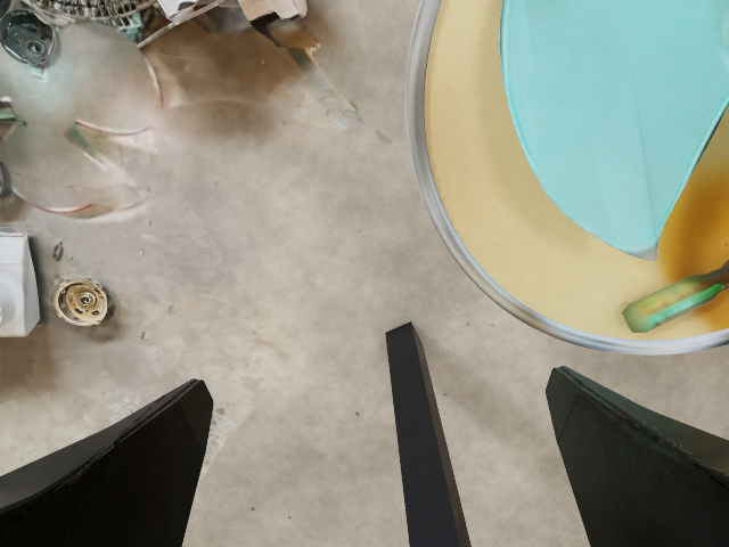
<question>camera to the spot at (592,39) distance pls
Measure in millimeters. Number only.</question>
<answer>329</answer>
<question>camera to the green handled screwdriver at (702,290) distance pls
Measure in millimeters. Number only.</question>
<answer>405</answer>
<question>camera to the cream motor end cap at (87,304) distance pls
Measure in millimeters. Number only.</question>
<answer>1014</answer>
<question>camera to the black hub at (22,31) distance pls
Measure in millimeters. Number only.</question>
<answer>857</answer>
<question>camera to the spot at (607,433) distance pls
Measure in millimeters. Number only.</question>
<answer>110</answer>
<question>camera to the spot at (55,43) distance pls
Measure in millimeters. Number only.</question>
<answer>876</answer>
